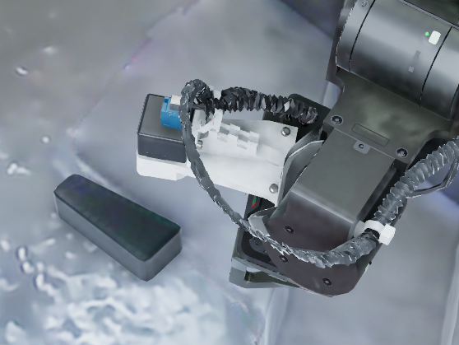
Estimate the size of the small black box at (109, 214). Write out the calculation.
Physical size ≈ 9.3 cm
Opposite edges: (64, 180), (171, 260)
Size in pixels = √((171 − 64)² + (260 − 180)²) = 134 px
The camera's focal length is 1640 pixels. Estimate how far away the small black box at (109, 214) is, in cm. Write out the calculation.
Depth = focal length × physical size ÷ size in pixels = 1640 × 9.3 ÷ 134 = 113.8 cm
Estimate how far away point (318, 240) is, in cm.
83.2
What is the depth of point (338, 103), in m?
0.853
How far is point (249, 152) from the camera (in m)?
0.942
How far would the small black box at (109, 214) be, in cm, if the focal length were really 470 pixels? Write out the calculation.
Depth = focal length × physical size ÷ size in pixels = 470 × 9.3 ÷ 134 = 32.6 cm
